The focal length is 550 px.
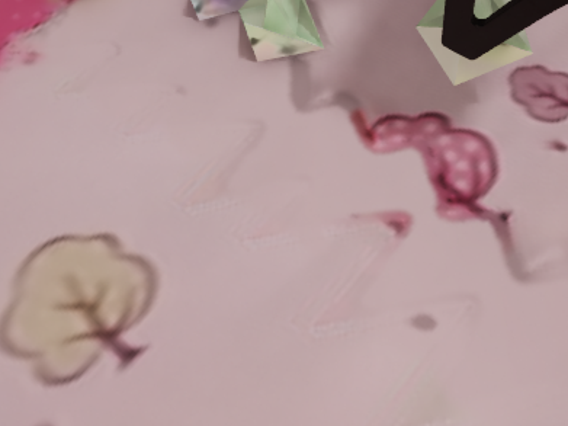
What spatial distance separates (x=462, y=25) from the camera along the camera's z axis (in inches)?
7.82

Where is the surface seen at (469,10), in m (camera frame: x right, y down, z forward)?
(0.066, -0.073, 0.193)

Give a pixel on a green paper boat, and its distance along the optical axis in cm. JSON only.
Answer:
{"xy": [268, 15], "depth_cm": 30.1}

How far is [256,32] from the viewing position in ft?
0.958

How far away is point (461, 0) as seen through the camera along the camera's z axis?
19.1 cm

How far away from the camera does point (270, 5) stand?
0.980 feet

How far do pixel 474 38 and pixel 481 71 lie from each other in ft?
0.119

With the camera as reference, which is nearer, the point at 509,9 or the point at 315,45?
the point at 509,9

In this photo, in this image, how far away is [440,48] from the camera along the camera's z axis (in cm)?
23.5

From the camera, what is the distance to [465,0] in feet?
0.626

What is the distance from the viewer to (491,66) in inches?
9.14

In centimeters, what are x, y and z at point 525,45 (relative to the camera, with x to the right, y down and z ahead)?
(10.6, -7.6, 23.7)

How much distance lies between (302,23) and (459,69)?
120 mm

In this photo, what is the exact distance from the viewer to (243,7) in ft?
1.070

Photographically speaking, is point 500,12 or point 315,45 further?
point 315,45

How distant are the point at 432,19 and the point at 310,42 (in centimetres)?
7.8
